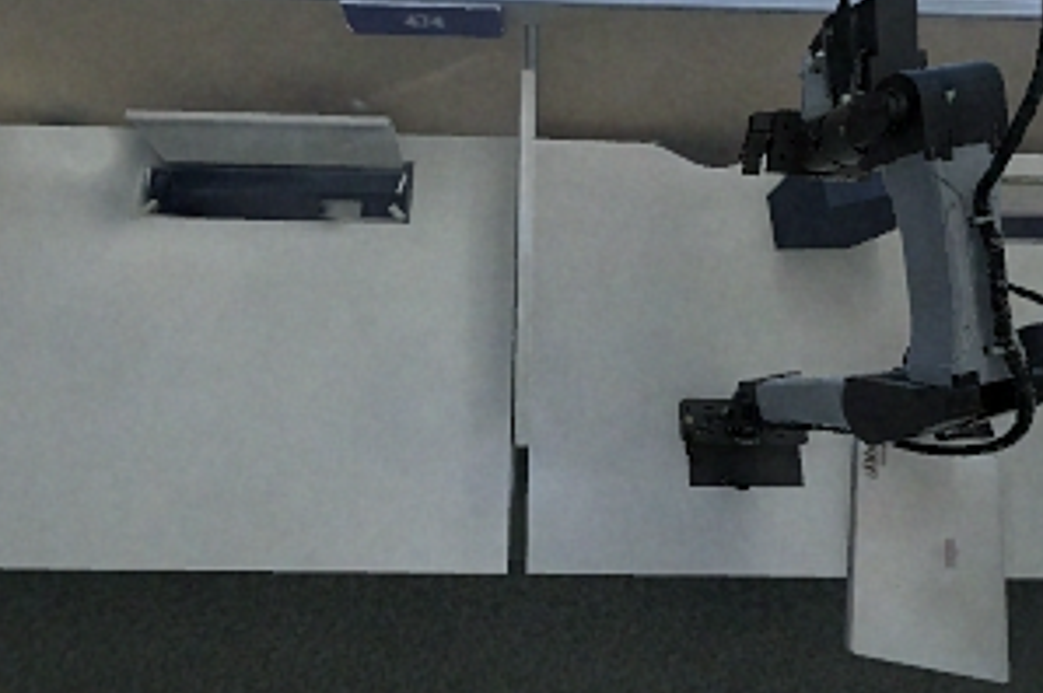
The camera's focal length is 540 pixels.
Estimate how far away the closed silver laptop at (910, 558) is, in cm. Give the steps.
True size: about 23.8 cm
Edges: (847, 556), (1004, 563)
Size in the image = sqrt((1004 - 847)^2 + (563 - 556)^2) = 157 px
Distance from the camera = focal length * true size / size in the image = 540 * 23.8 / 157 = 81.9 cm
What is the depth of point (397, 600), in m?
1.468
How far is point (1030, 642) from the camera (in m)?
1.478
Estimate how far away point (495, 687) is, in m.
1.419
